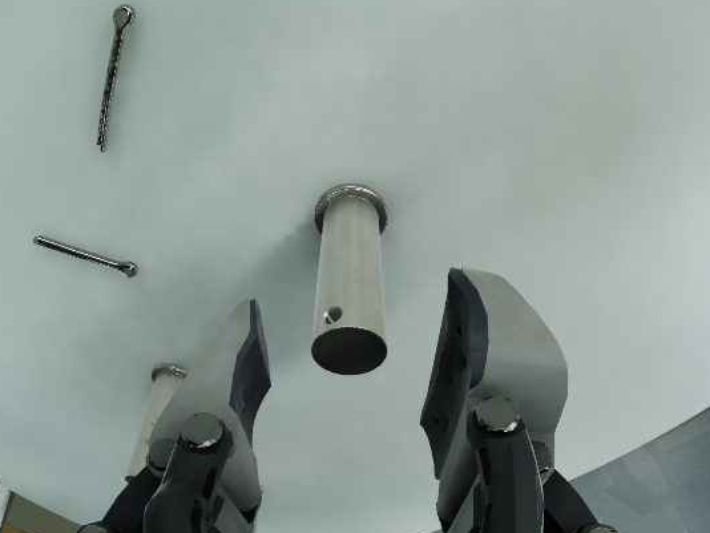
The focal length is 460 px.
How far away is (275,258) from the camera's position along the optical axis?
177 mm

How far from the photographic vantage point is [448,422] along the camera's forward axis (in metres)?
0.112

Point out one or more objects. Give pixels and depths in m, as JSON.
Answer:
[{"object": "silver metal pin", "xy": [338, 305], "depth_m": 0.114}, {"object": "silver cotter pin", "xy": [117, 41], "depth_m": 0.118}]

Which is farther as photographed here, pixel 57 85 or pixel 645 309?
pixel 645 309

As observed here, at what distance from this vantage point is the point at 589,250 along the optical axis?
17.4cm

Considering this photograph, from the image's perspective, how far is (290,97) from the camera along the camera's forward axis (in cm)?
13.6

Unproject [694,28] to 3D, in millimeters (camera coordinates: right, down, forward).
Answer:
(118, -83, 112)

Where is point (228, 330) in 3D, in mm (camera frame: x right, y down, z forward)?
(-31, 16, 107)

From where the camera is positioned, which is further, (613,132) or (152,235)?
(152,235)

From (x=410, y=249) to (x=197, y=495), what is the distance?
4.99 inches

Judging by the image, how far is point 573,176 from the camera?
0.152 metres

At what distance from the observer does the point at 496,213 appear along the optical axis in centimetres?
16.3

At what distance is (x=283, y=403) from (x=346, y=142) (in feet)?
0.505

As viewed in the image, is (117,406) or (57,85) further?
(117,406)

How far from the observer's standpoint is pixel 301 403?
240 millimetres

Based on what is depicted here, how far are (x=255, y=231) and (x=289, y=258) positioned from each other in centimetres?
1.7

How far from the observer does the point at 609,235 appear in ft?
0.555

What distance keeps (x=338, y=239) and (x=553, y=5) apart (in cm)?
10.0
